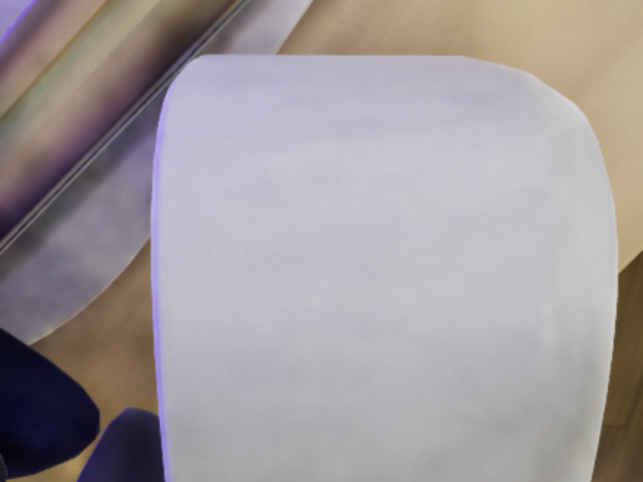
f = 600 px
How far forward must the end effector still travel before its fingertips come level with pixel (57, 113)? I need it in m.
Around 0.048m forward.

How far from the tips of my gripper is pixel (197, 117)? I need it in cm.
Looks like 3.7cm.

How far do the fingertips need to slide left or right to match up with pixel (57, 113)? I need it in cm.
Just about 5.4cm left.

